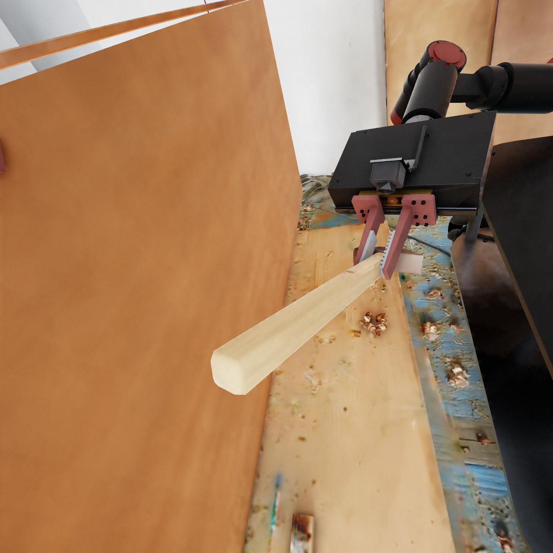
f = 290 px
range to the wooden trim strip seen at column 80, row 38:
179 millimeters
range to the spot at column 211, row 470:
265 millimeters
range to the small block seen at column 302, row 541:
297 millimeters
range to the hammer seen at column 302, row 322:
158 millimeters
